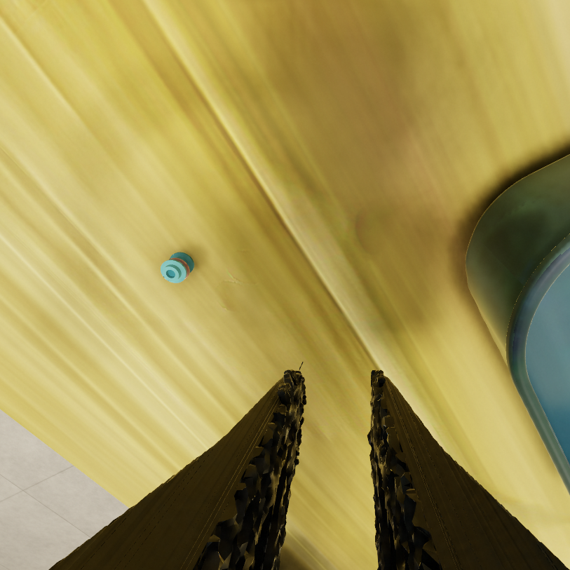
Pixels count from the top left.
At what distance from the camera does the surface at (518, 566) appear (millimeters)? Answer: 35 millimeters
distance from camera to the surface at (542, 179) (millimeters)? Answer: 99 millimeters
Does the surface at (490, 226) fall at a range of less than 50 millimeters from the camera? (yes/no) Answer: no
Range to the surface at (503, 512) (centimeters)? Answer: 4.2 centimeters
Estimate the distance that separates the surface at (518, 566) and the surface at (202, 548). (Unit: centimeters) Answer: 3.4 centimeters
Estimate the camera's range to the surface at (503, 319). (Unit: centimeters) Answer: 9.7 centimeters
